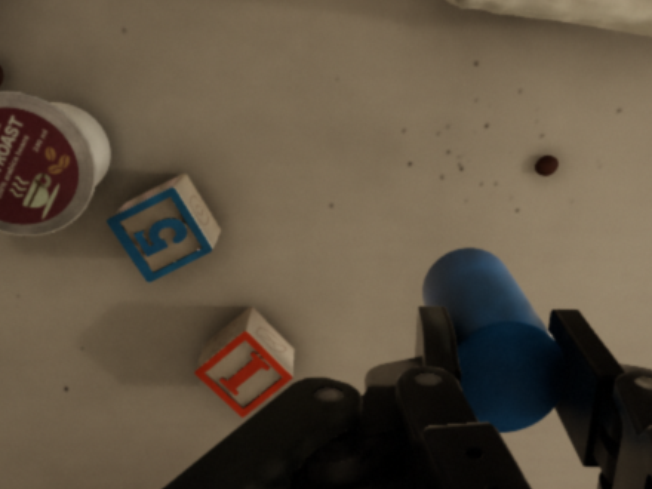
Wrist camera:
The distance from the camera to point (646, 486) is 4 inches.
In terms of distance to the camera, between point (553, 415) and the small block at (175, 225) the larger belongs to point (553, 415).
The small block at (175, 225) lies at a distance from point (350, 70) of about 4 inches.
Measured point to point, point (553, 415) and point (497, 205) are 5 inches apart.
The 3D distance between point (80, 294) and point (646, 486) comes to 10 inches.
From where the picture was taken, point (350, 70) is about 11 inches away.
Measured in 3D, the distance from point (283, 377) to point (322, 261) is 2 inches.
